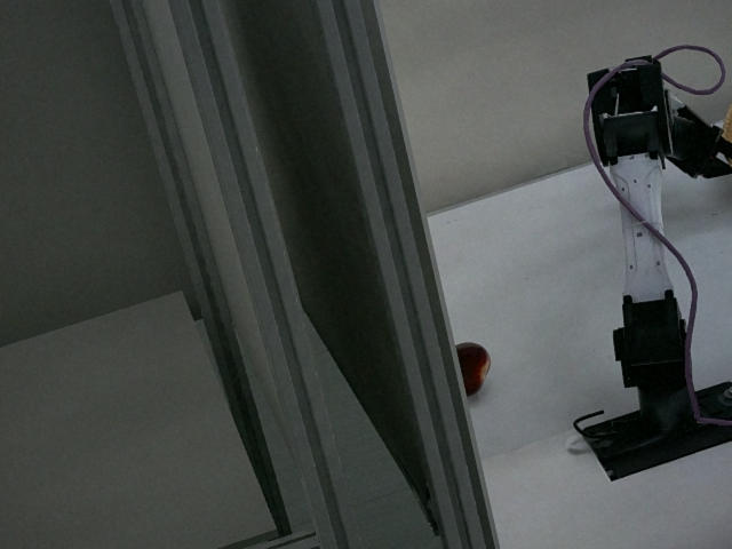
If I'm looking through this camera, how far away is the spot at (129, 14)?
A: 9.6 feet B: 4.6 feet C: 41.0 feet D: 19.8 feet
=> A
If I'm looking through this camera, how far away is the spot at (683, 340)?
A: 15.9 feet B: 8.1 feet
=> B
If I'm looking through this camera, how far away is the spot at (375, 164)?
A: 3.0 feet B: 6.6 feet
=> B
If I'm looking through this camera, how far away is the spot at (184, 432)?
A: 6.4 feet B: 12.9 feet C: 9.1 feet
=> C
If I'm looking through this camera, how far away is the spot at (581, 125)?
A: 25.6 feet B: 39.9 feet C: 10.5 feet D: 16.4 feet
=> C
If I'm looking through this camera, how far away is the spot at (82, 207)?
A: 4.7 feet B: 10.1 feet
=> B
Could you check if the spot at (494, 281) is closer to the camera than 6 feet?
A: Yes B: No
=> B
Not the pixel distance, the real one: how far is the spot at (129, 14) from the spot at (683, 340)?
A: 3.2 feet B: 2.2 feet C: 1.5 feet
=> A
